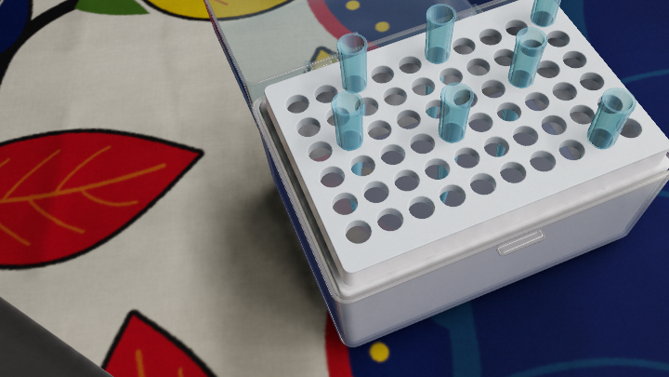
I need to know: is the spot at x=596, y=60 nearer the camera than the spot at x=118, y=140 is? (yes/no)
yes
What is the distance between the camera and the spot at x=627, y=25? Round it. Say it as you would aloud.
thirty-two centimetres
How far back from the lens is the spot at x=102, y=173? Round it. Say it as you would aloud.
twenty-nine centimetres
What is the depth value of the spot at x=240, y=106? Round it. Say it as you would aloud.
thirty-one centimetres
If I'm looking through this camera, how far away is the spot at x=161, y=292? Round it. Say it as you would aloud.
twenty-six centimetres
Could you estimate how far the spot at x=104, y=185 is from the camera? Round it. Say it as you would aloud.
twenty-nine centimetres
